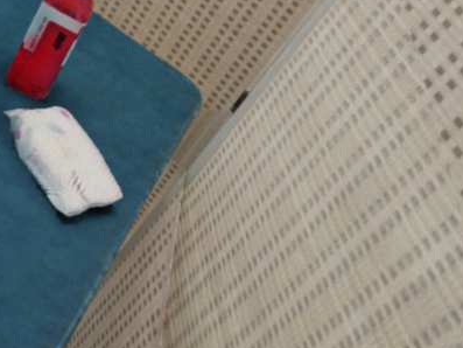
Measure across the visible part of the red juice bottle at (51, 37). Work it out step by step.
Real size ≈ 5.9 cm
Opposite edges: (29, 26), (73, 49)
Size in pixels = √((73 − 29)² + (49 − 26)²) = 50 px
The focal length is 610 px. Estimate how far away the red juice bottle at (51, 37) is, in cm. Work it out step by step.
Distance from the camera = focal length × real size ÷ size in pixels = 610 × 5.9 ÷ 50 = 72.0 cm
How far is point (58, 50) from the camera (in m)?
0.761
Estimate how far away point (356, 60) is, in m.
0.672
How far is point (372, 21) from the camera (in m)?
0.669
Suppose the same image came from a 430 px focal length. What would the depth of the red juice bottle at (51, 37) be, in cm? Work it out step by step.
Distance from the camera = focal length × real size ÷ size in pixels = 430 × 5.9 ÷ 50 = 50.7 cm
